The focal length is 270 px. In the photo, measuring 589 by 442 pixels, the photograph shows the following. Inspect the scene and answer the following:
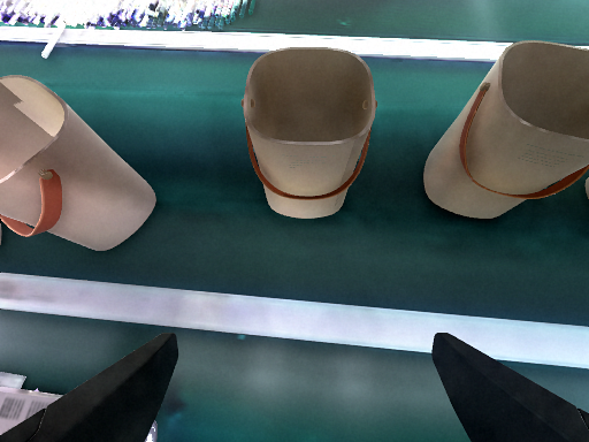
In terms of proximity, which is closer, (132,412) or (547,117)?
(132,412)

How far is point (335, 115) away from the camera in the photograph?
0.295m

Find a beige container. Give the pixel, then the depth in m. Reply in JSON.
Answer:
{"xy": [78, 193], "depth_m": 0.238}

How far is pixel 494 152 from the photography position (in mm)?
231

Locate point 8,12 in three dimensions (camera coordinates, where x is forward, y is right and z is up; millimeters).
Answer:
(470, -504, 368)

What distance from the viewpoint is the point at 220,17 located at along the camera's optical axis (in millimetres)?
466

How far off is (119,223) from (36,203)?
0.273 feet

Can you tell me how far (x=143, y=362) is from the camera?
7.2 cm

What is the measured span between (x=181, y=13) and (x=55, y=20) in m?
0.221

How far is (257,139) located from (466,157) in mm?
194

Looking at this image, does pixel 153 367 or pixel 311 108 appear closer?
pixel 153 367

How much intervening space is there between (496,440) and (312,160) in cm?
18.3

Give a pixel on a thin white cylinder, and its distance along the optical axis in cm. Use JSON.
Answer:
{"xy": [61, 29], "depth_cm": 45.2}

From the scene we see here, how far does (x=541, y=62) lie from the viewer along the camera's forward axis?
0.244 m

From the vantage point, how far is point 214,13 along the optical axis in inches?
18.41

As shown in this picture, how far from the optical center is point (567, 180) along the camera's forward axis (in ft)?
0.796

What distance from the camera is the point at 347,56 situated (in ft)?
0.762

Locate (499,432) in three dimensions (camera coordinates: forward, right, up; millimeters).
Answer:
(64, 49, -50)

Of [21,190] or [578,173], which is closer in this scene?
[21,190]
